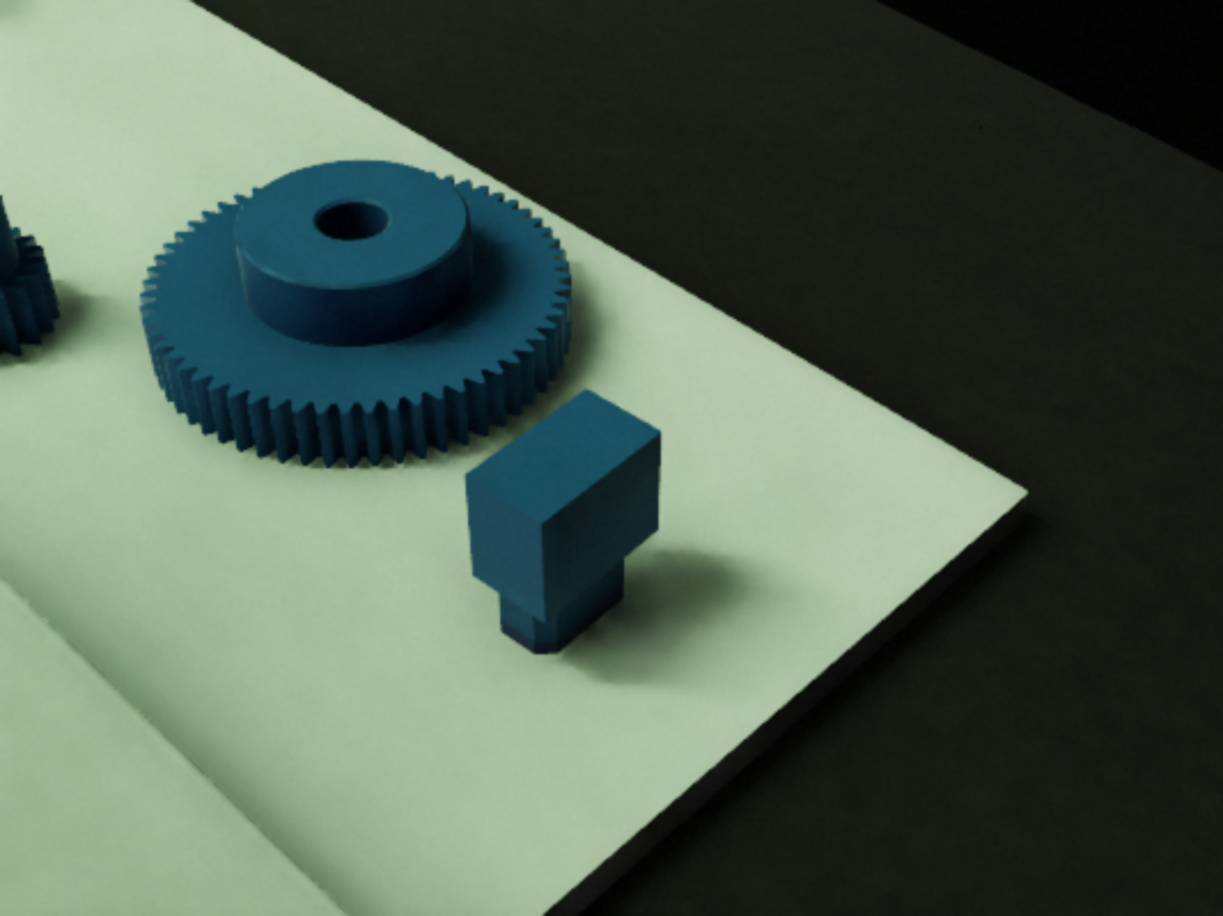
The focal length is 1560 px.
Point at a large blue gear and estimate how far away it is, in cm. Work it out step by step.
Position in the image: (331, 343)
Opposite edges: (142, 314), (571, 314)
Apparent size = 571 - 142 = 429 px
Real size ~ 6.1 cm
Depth = focal length * real size / apparent size = 1560 * 6.1 / 429 = 22.2 cm
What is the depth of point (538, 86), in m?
0.311
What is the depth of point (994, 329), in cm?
25.9
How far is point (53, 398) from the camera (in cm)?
22.3
